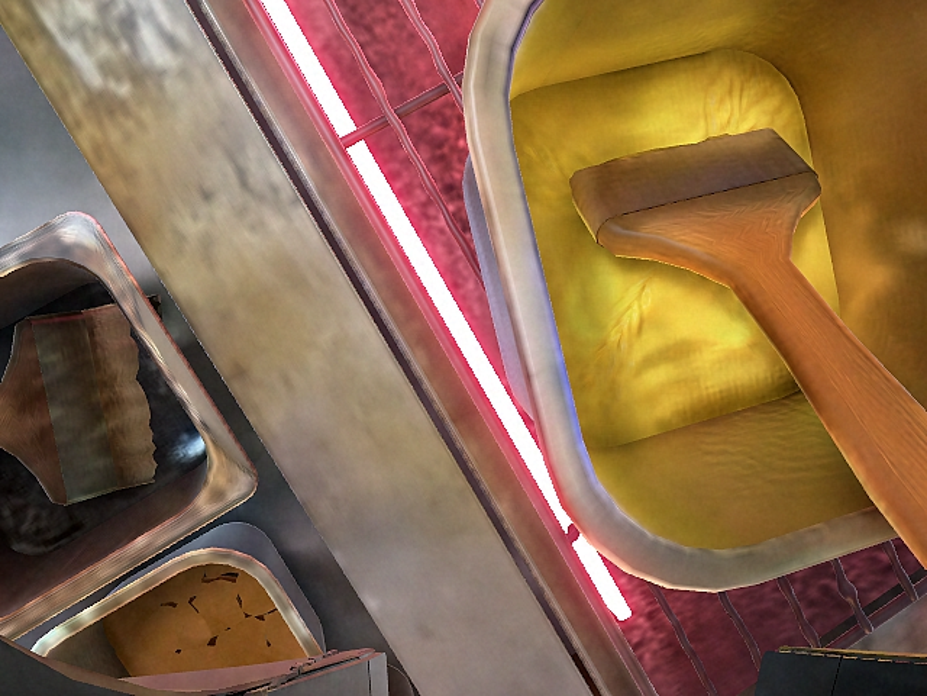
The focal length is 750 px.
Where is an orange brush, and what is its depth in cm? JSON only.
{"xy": [737, 200], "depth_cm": 20.3}
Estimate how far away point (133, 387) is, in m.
0.43
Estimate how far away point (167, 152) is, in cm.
26.6
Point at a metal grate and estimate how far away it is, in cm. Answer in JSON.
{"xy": [387, 119], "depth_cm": 24.0}
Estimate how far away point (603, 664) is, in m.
0.27
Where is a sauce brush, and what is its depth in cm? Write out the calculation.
Position in the image: (84, 442)
Edge pixels: (55, 313), (86, 498)
Span in pixels = √((86 − 55)² + (498 − 313)²) = 188 px
True span ≈ 10.1 cm
Depth = focal length × true span ÷ span in pixels = 750 × 10.1 ÷ 188 = 40.3 cm
